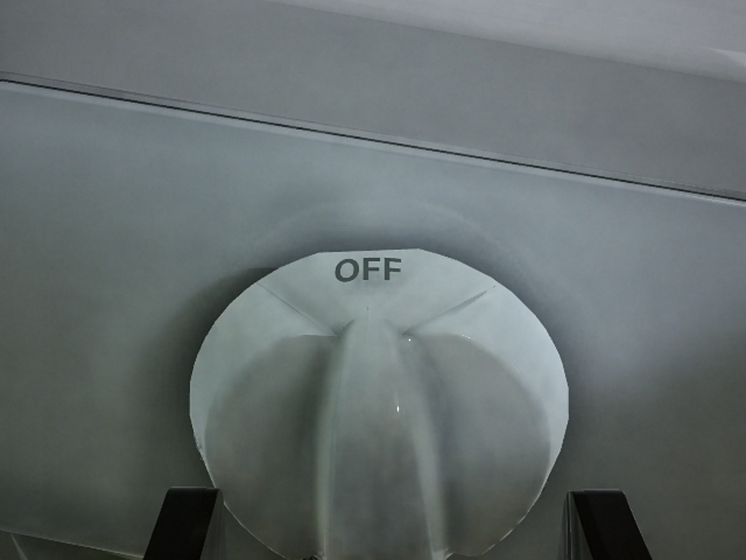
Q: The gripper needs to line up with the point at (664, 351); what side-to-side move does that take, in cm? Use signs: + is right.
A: 4.7
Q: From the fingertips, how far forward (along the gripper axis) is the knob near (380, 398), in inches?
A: 0.2
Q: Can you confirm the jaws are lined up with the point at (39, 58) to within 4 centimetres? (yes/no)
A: no
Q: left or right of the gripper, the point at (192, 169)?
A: left
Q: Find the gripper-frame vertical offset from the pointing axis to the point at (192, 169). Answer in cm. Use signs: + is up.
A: 4.0
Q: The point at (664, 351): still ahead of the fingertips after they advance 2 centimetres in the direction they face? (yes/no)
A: yes
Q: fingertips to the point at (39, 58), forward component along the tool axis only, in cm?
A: 3.7
